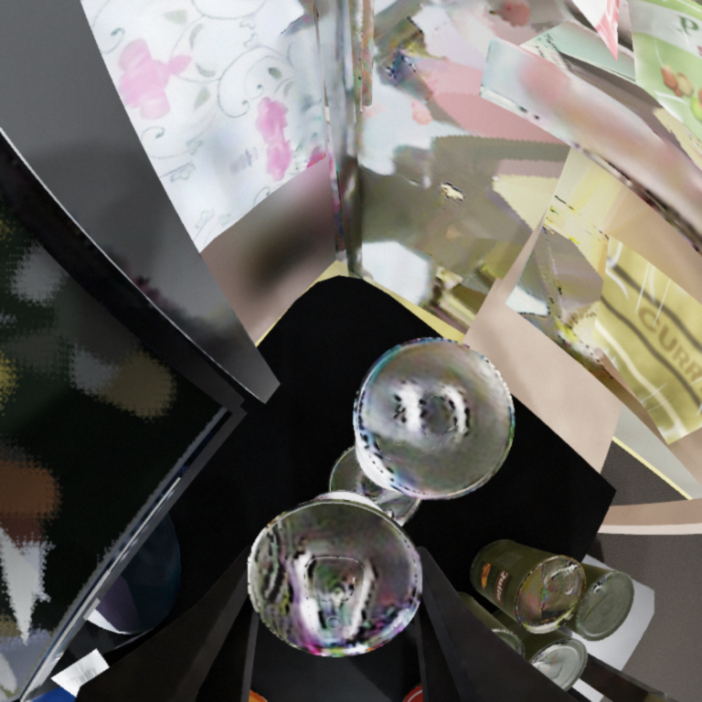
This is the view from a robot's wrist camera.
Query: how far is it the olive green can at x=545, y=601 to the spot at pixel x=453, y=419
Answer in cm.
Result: 16.3 cm
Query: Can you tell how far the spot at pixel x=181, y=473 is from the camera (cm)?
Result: 19.1 cm
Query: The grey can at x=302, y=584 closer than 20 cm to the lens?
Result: yep
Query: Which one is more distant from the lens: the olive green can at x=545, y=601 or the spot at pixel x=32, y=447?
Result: the olive green can at x=545, y=601
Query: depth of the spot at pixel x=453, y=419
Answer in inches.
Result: 4.2 in
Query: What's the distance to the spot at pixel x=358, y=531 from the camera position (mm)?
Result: 93 mm
